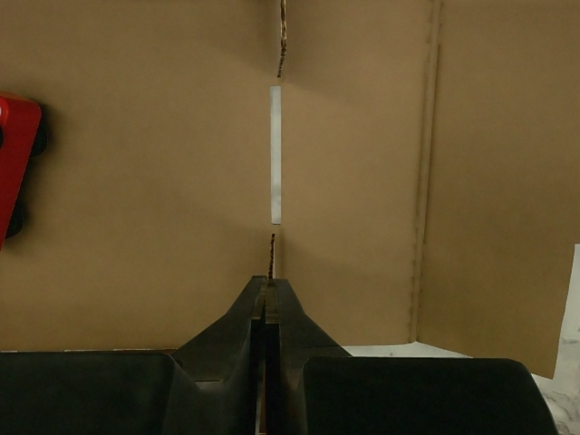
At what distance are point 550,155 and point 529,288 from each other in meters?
0.05

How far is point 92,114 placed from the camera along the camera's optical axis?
18.8cm

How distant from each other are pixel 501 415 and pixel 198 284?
0.18 metres

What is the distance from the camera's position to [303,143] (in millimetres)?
194

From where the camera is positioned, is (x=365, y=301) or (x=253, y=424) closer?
(x=253, y=424)

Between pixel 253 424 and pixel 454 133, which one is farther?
pixel 454 133

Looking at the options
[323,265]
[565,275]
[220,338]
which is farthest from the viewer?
[323,265]

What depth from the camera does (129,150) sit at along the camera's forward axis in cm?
19.2

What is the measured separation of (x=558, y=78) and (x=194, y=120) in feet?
0.46

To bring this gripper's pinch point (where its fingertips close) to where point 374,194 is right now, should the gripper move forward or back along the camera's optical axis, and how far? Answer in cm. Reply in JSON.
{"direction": "forward", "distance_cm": 5.4}

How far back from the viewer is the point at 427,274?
0.21m

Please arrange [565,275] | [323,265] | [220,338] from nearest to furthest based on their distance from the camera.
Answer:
1. [220,338]
2. [565,275]
3. [323,265]

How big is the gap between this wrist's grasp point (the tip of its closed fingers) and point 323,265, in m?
0.07

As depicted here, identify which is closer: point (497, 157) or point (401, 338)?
point (497, 157)

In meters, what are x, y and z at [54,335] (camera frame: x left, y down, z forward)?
(0.110, 0.055, 0.209)

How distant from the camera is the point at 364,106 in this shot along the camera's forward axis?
0.19 meters

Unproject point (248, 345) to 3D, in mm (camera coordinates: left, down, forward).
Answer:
(10, 30, 104)

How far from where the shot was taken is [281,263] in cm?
20.6

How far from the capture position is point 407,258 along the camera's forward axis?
0.681 ft

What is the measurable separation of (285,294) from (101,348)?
12.8 centimetres

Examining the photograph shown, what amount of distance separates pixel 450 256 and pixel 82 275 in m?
0.17

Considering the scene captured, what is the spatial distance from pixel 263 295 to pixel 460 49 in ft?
0.43

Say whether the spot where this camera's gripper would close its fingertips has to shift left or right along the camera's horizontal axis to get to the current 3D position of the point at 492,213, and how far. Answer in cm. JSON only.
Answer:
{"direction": "right", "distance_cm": 9.0}

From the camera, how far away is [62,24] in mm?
179

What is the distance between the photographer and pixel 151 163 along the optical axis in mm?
193

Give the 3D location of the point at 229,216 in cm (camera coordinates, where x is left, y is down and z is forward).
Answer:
(2.7, -0.1, 20.0)

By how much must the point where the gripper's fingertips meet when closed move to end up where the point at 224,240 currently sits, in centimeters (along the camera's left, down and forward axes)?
(2.4, -0.8, 5.6)
